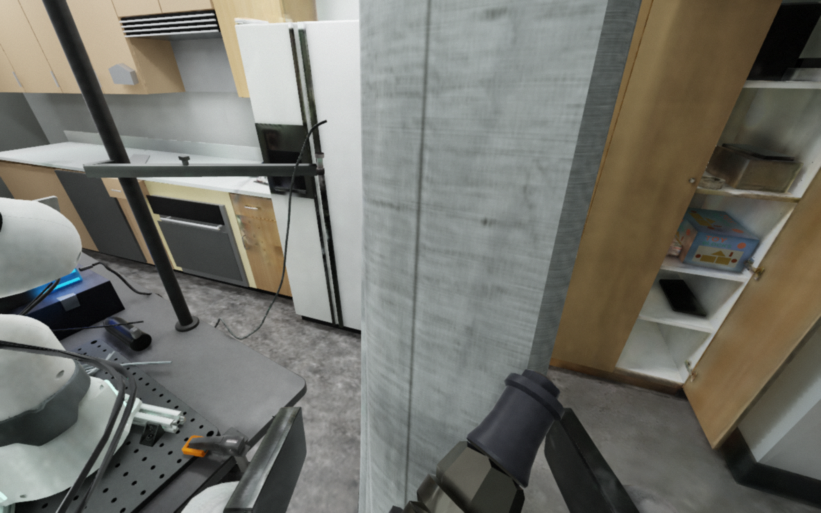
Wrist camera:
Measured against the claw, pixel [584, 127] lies right.
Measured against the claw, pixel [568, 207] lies right.
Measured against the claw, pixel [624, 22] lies right.
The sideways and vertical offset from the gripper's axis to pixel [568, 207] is 0.132 m to the right and 0.052 m up.
